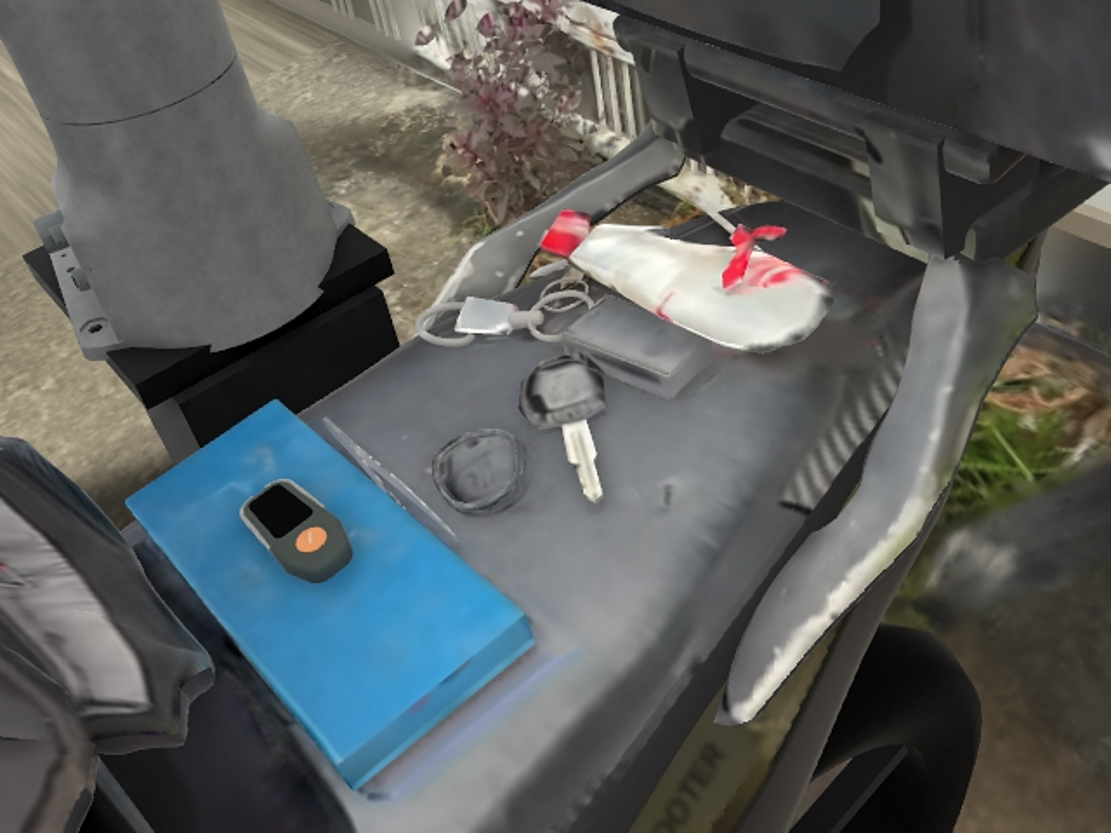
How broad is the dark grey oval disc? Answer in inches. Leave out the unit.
1.5
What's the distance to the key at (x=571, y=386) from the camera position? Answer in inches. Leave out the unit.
19.7
